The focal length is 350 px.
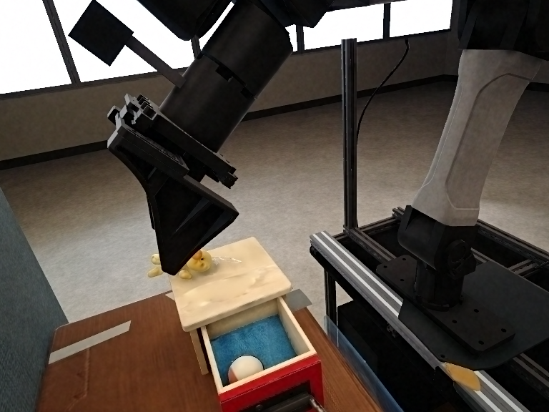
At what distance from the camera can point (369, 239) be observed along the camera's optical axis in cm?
69.7

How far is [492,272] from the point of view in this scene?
569 mm

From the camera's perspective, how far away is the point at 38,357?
0.53 metres

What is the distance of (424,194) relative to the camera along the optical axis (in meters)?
0.44

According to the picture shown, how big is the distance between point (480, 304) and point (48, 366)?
0.64m

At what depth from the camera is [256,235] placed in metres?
2.05

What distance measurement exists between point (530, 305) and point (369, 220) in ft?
5.18

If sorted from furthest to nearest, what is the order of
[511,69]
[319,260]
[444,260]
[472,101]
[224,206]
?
1. [319,260]
2. [444,260]
3. [472,101]
4. [511,69]
5. [224,206]

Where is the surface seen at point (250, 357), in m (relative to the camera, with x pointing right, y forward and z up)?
(-0.027, 0.399, -0.173)

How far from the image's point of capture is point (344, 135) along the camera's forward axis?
65.9cm

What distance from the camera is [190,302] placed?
0.46m

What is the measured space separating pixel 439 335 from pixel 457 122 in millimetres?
280

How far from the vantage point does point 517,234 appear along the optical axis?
5.873 ft

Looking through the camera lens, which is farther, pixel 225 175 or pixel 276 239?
pixel 276 239

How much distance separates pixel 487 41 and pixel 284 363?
1.362ft

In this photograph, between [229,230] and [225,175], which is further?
[229,230]

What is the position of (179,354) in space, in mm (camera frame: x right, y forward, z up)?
(-141, 515, -219)

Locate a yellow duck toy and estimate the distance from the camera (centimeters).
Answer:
[198,264], 50.2 centimeters
